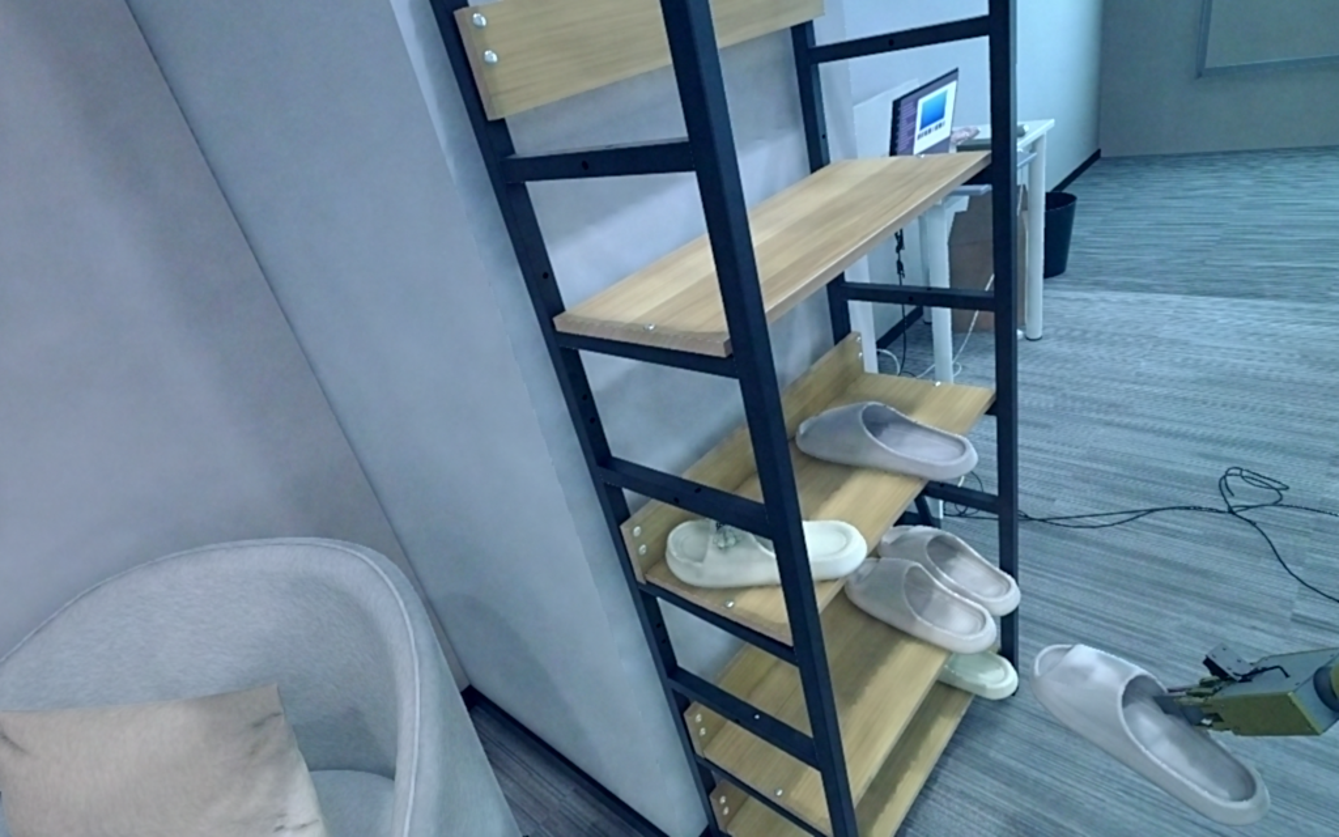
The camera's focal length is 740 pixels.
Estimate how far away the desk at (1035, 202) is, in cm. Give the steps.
Physical span ~ 76.0 cm
Opposite edges: (1035, 120), (1035, 341)
Apparent span = 341 - 120 = 221 px
Depth = focal length * physical span / apparent span = 740 * 76.0 / 221 = 254.5 cm
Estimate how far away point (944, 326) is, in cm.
212.9
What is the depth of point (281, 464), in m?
1.337
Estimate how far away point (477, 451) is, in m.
1.033
